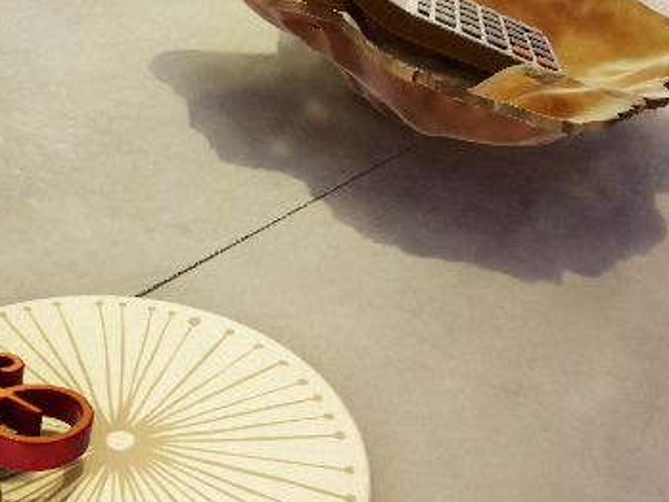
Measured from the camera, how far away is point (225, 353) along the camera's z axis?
0.211 meters

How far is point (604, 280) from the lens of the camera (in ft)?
1.007

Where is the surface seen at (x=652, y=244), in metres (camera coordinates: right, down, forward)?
(0.126, -0.003, 0.344)

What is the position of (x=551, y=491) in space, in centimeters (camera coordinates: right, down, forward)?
(5.1, 5.6, 20.7)

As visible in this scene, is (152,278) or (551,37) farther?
(551,37)

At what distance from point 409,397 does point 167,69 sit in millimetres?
222

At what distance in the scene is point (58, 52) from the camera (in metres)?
0.378

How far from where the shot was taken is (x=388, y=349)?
24.2 centimetres

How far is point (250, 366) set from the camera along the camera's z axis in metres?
0.209

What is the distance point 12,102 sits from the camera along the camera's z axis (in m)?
0.325

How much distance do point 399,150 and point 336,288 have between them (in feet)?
0.400

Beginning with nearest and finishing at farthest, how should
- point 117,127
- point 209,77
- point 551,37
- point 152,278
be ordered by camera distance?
point 152,278
point 117,127
point 209,77
point 551,37

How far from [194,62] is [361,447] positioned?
25.9 centimetres

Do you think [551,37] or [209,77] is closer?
[209,77]

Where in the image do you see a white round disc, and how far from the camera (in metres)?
(276,497), 0.176 metres

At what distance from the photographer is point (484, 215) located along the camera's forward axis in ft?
1.088

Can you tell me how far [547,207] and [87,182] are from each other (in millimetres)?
177

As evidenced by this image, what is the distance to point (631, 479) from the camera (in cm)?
21.6
